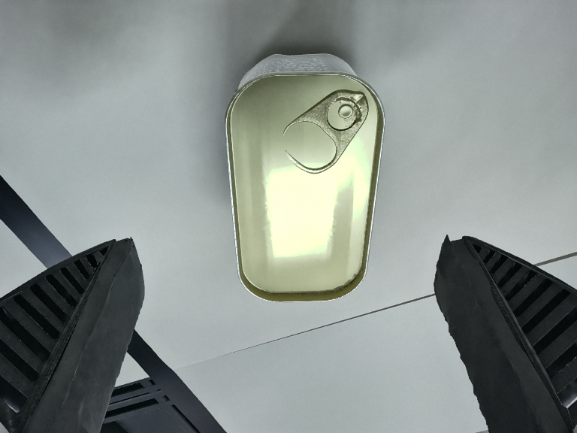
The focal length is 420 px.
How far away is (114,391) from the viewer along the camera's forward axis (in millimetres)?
314

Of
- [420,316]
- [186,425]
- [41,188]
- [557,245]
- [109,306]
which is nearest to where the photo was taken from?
[109,306]

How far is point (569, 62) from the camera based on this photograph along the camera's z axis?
185mm

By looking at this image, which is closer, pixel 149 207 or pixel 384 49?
pixel 384 49

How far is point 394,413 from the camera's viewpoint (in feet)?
1.068

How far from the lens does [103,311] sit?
0.340 feet

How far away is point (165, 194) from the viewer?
0.705 feet

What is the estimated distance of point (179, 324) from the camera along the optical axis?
0.266m

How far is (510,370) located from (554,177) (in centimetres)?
16.5

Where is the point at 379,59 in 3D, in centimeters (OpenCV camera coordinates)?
(4.0, -6.8, 18.2)

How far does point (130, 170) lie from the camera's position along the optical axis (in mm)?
207

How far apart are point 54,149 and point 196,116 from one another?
71 mm

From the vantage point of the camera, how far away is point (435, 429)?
0.340 meters

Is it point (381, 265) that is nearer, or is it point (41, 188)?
point (41, 188)

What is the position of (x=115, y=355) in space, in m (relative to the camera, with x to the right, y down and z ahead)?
(-0.045, 0.036, 0.109)

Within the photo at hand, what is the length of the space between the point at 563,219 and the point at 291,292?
0.522 ft

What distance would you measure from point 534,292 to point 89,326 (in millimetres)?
112
